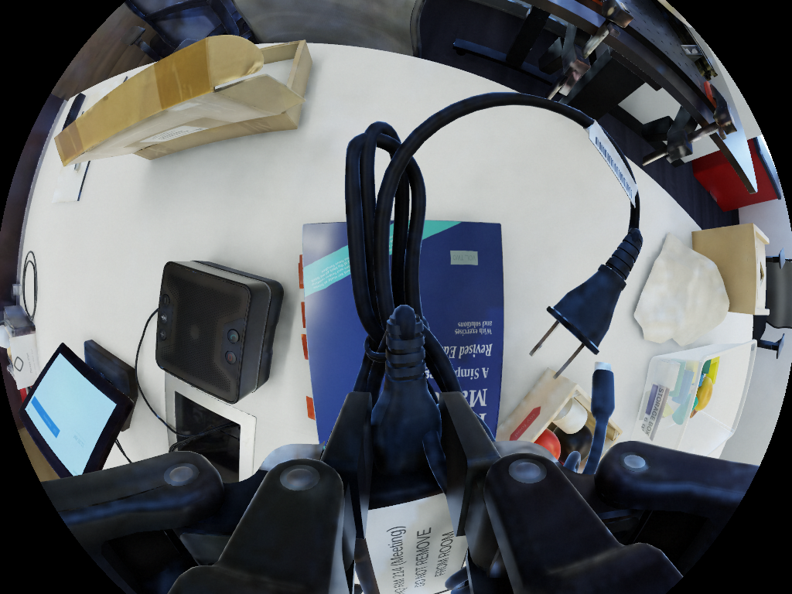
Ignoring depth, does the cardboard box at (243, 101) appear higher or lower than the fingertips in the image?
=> higher
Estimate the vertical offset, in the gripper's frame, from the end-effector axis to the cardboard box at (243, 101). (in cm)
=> 19.2 up
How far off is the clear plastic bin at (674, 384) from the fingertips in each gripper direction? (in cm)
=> 38.0 right / 8.7 down / 14.8 forward
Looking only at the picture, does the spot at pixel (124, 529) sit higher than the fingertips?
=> no
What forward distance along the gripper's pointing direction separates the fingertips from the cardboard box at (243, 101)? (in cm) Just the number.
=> 8.9
